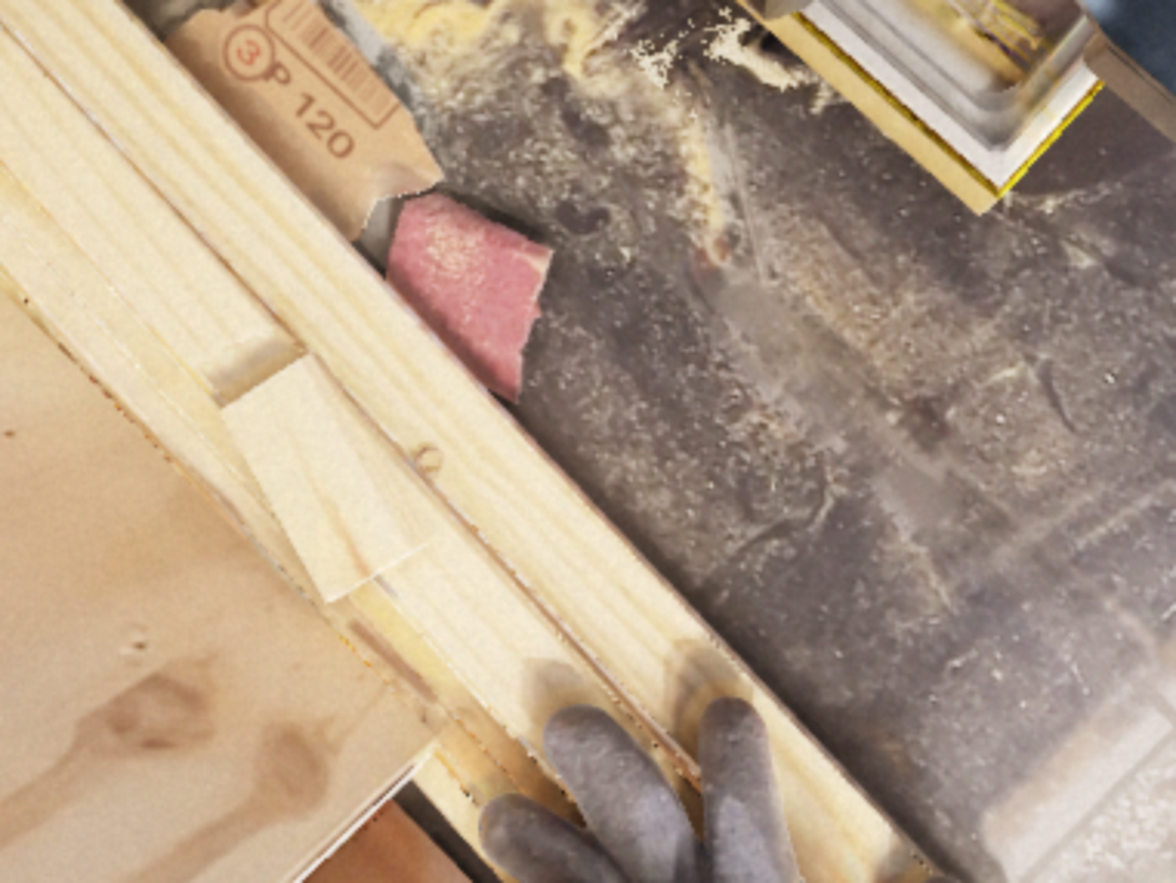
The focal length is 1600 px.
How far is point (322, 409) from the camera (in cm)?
46.2
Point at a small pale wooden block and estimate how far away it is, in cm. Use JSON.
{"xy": [316, 498], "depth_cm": 46.0}
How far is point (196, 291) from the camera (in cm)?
47.9
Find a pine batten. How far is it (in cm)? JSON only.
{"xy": [146, 233], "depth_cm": 48.2}
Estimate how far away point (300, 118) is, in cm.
50.9
